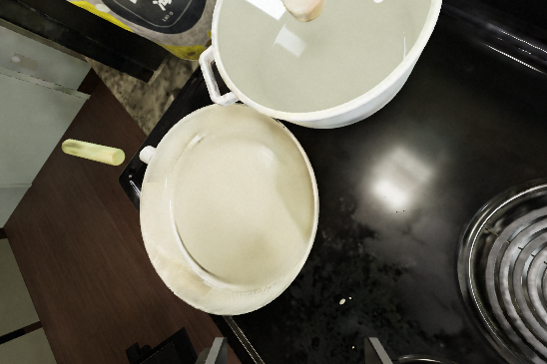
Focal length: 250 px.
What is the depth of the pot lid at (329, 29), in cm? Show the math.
True span ≈ 24.0 cm
Opposite edges: (211, 29), (431, 29)
Span in pixels = 431 − 211 = 220 px
Distance = focal length × true span ÷ span in pixels = 250 × 24.0 ÷ 220 = 27.3 cm
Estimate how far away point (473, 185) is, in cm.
30.2
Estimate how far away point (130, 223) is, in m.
1.715
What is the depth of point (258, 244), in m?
0.374
